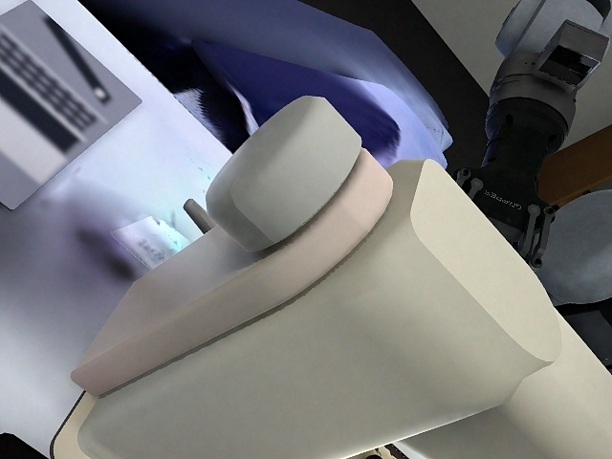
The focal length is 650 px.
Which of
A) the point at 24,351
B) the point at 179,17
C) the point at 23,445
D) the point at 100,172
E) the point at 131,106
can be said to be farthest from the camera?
the point at 179,17

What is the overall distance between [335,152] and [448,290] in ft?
0.262

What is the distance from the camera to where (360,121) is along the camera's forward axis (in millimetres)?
699

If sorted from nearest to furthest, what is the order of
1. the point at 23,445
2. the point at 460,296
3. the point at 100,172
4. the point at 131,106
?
the point at 460,296
the point at 23,445
the point at 100,172
the point at 131,106

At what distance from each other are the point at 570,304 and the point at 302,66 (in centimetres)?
40.5

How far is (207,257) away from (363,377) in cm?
11.7

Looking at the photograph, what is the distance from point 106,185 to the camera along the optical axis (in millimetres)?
501

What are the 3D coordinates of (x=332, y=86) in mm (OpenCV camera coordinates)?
(29, -157, 719)

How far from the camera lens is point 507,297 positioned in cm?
32.1

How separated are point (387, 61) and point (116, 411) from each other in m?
0.580

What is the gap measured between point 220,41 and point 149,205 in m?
0.302

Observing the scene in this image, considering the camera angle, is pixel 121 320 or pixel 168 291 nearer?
pixel 168 291

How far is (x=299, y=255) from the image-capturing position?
297mm

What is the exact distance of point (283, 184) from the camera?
0.924ft

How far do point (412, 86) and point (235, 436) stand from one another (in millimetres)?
569

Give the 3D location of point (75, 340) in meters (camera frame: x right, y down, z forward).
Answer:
(-0.153, 0.074, 0.433)

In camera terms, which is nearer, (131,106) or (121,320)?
(121,320)

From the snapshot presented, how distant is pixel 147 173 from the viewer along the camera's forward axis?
534 millimetres

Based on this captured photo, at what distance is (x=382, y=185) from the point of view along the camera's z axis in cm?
30.6

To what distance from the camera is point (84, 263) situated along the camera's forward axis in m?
0.461

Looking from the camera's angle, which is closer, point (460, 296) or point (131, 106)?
point (460, 296)

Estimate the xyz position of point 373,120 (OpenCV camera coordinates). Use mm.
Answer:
(72, -117, 702)

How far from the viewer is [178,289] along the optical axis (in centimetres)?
37.6
